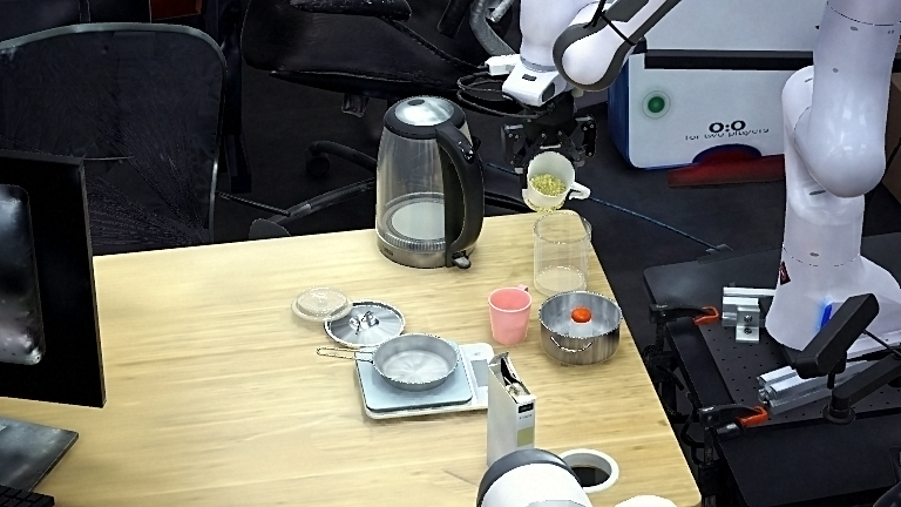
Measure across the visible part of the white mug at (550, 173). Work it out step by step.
True size ≈ 8.2 cm
Edges: (544, 152), (559, 204)
Size in pixels = √((559 - 544)² + (204 - 152)²) = 54 px
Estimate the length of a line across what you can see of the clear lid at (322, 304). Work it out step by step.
True size ≈ 9.2 cm
Edges: (290, 304), (353, 304)
Size in pixels = 353 - 290 = 63 px
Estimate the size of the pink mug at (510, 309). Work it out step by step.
True size ≈ 8.3 cm
Edges: (508, 287), (515, 343)
Size in pixels = √((515 - 508)² + (343 - 287)²) = 56 px
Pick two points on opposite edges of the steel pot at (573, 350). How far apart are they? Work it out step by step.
True size ≈ 11.2 cm
Edges: (541, 328), (619, 328)
Size in pixels = 619 - 541 = 78 px
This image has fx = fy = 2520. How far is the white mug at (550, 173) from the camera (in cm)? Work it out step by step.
Distance from the camera = focal length × true size / size in pixels = 2520 × 8.2 / 54 = 382.7 cm
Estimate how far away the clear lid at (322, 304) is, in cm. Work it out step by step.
Distance from the camera = focal length × true size / size in pixels = 2520 × 9.2 / 63 = 368.0 cm
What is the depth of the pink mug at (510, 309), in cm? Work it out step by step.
Distance from the camera = focal length × true size / size in pixels = 2520 × 8.3 / 56 = 373.5 cm
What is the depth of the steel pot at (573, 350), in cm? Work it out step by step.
Distance from the camera = focal length × true size / size in pixels = 2520 × 11.2 / 78 = 361.8 cm
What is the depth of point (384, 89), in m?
4.84
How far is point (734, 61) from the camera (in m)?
3.86
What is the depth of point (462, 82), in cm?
487.6
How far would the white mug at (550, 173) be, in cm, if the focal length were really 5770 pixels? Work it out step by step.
Distance from the camera = focal length × true size / size in pixels = 5770 × 8.2 / 54 = 876.2 cm
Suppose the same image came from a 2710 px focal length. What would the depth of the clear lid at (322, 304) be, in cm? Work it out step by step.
Distance from the camera = focal length × true size / size in pixels = 2710 × 9.2 / 63 = 395.7 cm
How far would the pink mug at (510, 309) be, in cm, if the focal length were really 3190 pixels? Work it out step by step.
Distance from the camera = focal length × true size / size in pixels = 3190 × 8.3 / 56 = 472.8 cm
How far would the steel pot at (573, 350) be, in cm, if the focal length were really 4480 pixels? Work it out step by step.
Distance from the camera = focal length × true size / size in pixels = 4480 × 11.2 / 78 = 643.3 cm
